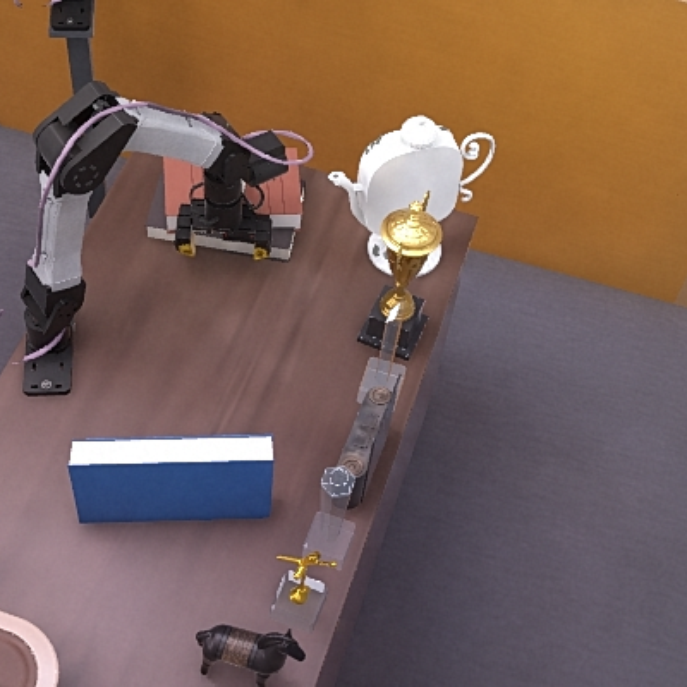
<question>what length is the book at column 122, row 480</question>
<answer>roughly 0.27 meters</answer>
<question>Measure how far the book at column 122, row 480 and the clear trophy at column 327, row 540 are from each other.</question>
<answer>roughly 0.29 meters</answer>
